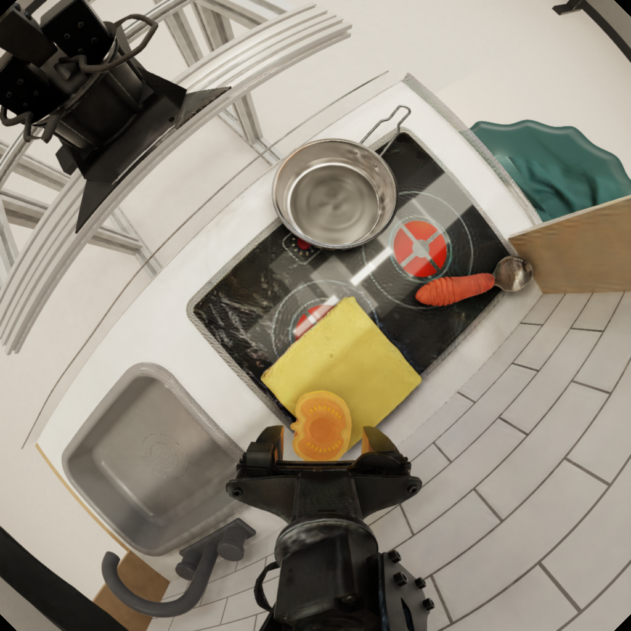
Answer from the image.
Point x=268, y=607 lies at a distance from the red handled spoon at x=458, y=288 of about 25.4 cm.
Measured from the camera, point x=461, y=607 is 8.1 cm away.
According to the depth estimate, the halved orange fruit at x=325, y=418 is 21.4 cm from the camera.
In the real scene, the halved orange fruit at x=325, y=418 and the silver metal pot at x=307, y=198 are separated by 17.9 cm, point to point.
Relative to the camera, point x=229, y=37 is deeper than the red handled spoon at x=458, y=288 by 10.9 cm.
